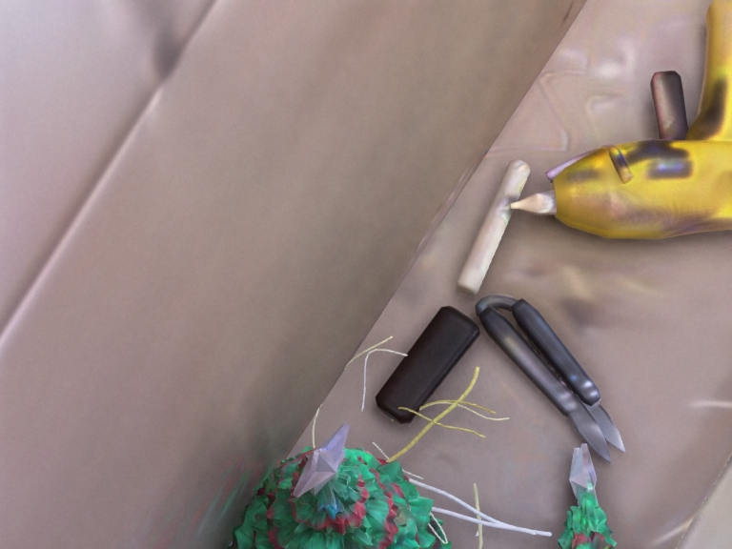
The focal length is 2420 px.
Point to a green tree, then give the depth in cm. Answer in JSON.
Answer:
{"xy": [364, 491], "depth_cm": 98.4}

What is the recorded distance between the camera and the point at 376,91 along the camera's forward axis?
94.3 centimetres

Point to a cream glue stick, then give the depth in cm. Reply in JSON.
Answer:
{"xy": [496, 226], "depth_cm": 115.6}

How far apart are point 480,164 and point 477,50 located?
129mm

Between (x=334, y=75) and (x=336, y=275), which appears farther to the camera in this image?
(x=336, y=275)

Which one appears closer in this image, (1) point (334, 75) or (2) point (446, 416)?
(1) point (334, 75)

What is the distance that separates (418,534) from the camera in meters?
1.046

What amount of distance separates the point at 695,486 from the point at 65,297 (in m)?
0.471

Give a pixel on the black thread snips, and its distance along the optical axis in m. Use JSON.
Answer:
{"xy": [585, 420], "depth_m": 1.125}

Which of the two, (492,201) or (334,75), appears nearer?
(334,75)

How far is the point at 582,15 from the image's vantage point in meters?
1.207

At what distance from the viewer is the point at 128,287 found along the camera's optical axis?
2.552ft

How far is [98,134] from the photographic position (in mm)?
687

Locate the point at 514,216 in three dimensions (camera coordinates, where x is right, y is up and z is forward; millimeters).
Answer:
(72, 28, 1169)

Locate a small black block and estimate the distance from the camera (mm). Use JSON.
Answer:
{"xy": [422, 368], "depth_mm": 1132}

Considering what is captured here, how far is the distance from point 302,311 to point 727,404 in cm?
23.4

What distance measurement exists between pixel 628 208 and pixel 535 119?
78mm

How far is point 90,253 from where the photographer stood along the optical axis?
28.60 inches

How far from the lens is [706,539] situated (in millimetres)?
1115

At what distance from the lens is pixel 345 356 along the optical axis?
113.2 centimetres

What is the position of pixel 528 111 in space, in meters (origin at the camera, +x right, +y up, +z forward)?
(0.080, 0.080, 1.189)
